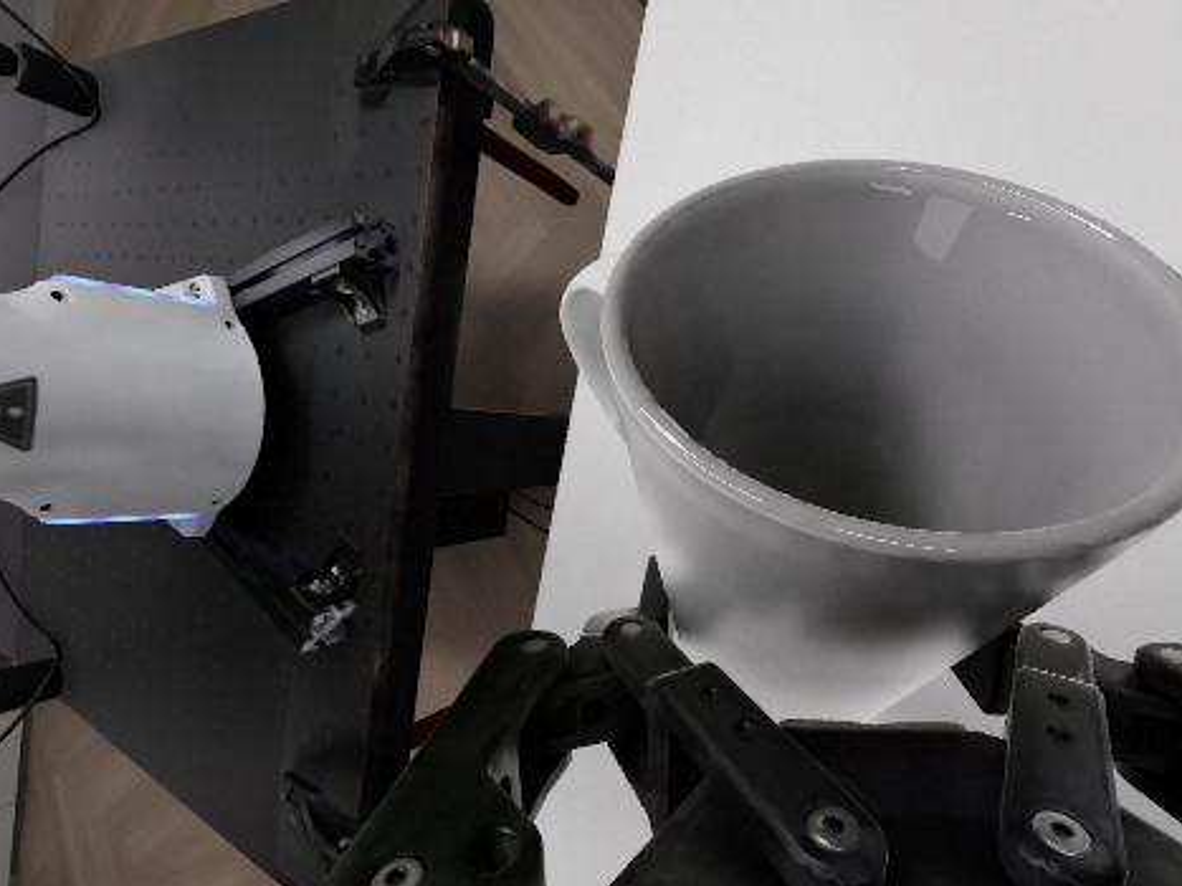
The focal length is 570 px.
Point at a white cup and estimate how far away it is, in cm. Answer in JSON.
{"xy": [998, 348], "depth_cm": 11.3}
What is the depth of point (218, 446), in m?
0.364
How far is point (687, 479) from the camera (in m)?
0.067
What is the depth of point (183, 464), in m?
0.356
